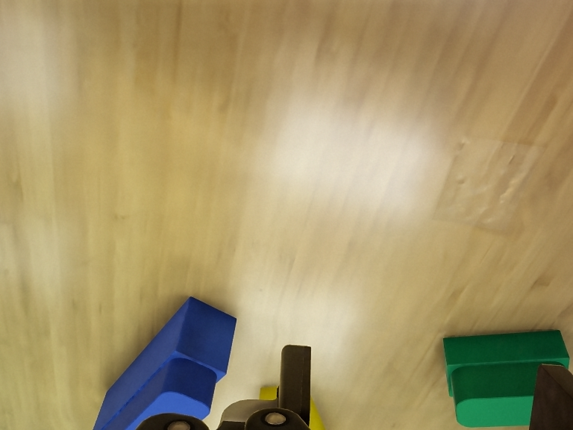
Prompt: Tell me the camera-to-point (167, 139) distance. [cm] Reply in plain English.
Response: 25.5 centimetres.

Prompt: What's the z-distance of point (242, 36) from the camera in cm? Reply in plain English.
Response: About 22.2 centimetres.

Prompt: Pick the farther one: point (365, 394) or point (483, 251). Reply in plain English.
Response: That would be point (365, 394).

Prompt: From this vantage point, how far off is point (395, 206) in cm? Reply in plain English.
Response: Roughly 26.9 centimetres.

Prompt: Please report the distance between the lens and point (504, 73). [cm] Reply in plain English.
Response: Roughly 22.3 centimetres.

